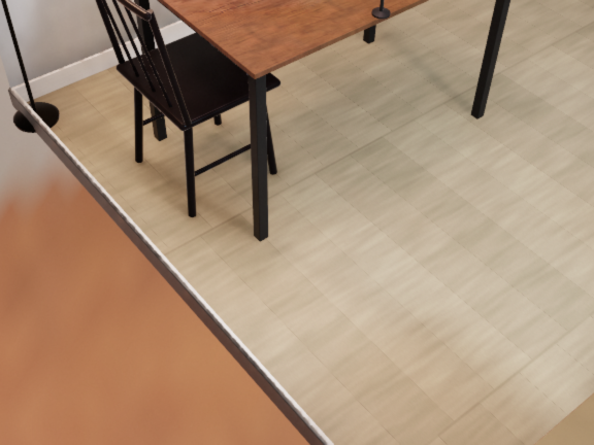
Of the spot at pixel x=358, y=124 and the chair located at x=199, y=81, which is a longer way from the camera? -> The spot at pixel x=358, y=124.
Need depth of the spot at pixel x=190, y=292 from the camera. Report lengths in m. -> 2.65 m.
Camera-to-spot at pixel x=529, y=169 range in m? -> 3.21 m.
